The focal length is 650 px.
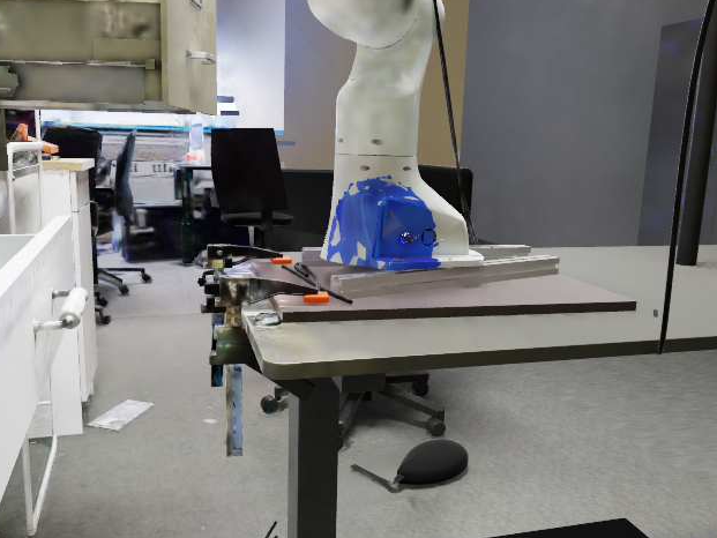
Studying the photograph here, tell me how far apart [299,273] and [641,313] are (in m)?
0.450

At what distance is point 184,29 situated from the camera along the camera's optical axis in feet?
3.527

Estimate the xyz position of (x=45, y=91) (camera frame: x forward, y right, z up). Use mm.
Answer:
(1014, -486, 275)

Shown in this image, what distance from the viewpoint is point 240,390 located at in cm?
77.0

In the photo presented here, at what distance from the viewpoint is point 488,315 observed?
2.539 feet

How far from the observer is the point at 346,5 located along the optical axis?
0.739 meters

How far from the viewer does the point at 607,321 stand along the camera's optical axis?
2.512 ft

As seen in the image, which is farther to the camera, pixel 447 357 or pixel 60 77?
pixel 60 77

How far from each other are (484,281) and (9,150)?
1.114 meters

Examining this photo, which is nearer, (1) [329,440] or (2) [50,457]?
(1) [329,440]

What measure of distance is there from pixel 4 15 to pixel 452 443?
1.644m

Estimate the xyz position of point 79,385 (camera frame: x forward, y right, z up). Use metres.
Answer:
(2.158, -0.925, -0.384)

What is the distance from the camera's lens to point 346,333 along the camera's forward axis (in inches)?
27.05

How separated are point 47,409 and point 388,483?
1.147m

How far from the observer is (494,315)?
2.546 ft

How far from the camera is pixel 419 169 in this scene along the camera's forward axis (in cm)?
249.2

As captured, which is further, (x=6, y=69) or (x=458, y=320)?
(x=6, y=69)

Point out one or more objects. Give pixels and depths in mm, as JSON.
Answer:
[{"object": "chair", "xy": [431, 426], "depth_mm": 2243}]
